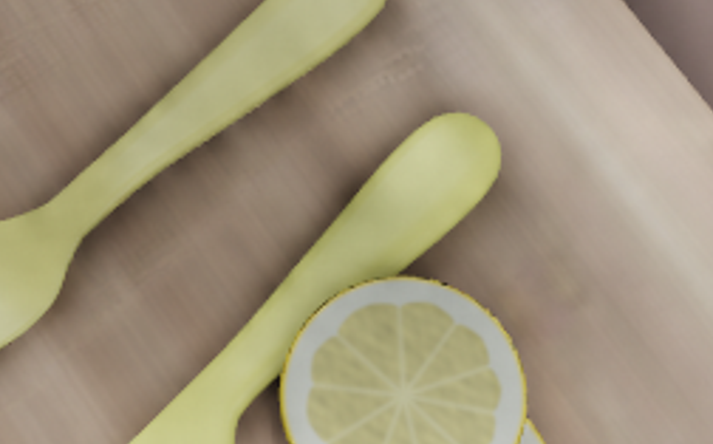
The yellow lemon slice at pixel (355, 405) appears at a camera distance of 40.8 cm.
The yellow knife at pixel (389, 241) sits 42.2 cm from the camera.
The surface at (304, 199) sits 43.2 cm from the camera.
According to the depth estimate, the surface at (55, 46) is 44.1 cm from the camera.
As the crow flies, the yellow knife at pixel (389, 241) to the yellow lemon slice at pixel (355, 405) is 4.1 cm.
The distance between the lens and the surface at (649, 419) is 41.8 cm.
